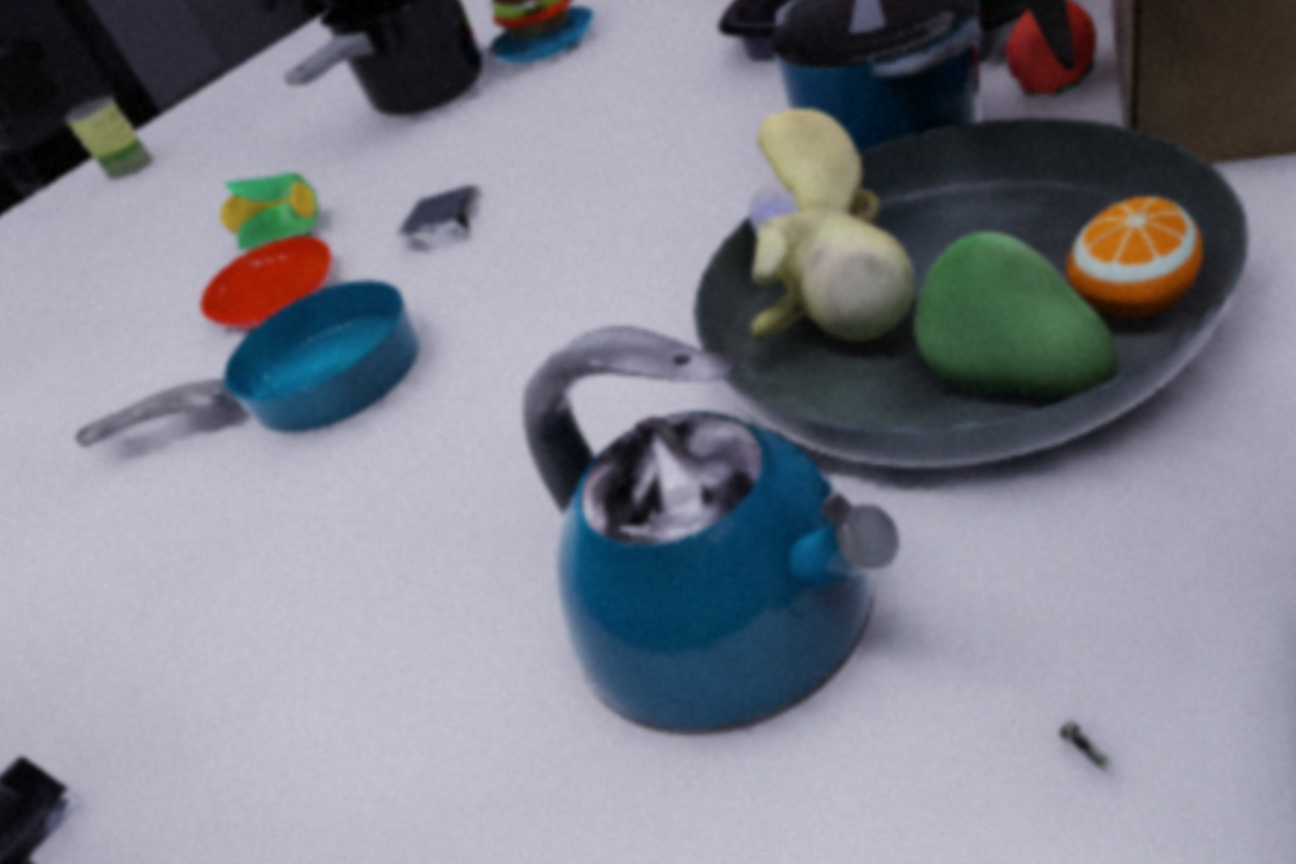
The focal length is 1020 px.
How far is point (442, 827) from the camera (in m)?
0.375
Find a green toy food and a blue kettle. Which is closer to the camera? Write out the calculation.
Green toy food: pixel (1009, 312), depth ≈ 41.1 cm
Blue kettle: pixel (695, 633), depth ≈ 34.2 cm
Depths: 34.2 < 41.1
Closer to the camera: blue kettle
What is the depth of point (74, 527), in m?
0.574
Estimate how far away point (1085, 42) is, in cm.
60.1
